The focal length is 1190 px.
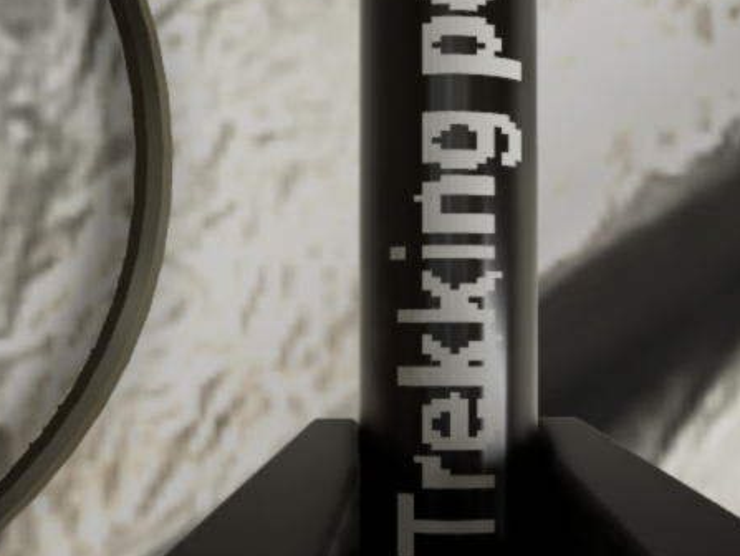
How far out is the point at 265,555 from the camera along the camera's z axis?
0.076 metres

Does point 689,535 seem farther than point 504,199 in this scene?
No

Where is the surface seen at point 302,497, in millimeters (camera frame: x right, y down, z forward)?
(-5, 16, 86)

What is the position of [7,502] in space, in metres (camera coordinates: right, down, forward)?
(-0.059, 0.036, 0.192)

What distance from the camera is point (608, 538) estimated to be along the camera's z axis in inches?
3.25

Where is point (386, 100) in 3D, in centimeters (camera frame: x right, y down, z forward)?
(0.1, -1.5, 10.2)

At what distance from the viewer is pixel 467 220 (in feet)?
0.323

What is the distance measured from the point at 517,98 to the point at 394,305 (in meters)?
0.020

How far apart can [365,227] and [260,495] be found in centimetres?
2.7

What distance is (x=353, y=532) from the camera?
0.299ft

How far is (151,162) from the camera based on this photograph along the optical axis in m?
0.196

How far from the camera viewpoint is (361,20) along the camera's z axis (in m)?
0.106

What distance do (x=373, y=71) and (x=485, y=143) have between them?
0.040 ft

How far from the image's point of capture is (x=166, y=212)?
197 millimetres

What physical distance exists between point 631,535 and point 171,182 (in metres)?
0.133

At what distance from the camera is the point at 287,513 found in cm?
8.3

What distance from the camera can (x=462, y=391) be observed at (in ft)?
0.320

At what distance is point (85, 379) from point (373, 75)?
0.351 ft

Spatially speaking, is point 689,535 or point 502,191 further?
point 502,191
